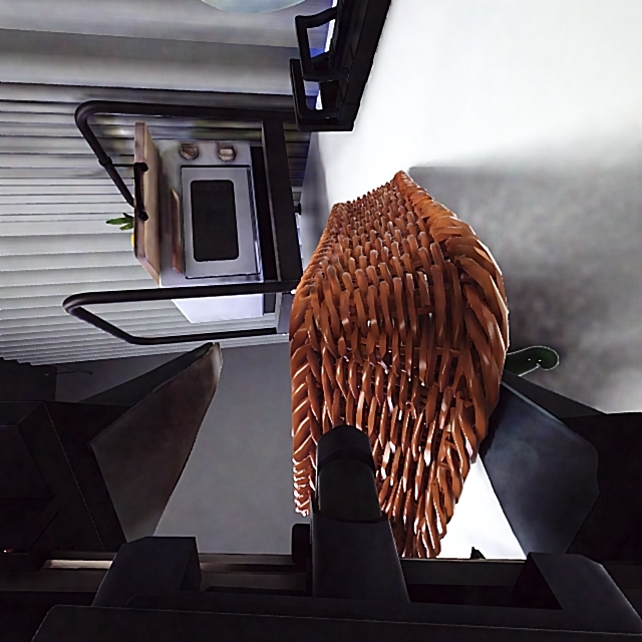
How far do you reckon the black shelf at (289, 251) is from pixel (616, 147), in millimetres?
About 480 mm

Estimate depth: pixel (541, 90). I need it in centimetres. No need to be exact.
About 17 cm

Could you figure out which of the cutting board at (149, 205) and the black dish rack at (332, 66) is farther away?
The cutting board

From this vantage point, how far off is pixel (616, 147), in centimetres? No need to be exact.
About 13 cm

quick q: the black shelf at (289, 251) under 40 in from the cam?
Yes

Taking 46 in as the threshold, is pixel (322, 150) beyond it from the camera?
No

